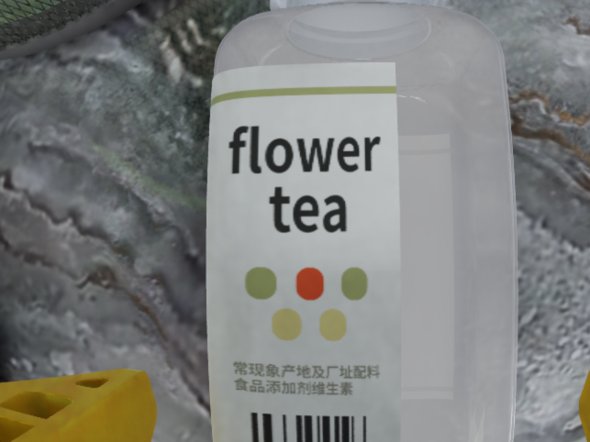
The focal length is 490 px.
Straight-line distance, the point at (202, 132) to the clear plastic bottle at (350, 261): 8cm.
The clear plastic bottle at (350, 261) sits 8cm from the camera.
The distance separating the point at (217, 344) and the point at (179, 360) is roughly 7cm.
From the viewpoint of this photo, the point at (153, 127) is 14cm away.
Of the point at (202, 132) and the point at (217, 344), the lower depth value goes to the point at (217, 344).
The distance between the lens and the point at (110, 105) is 15cm.
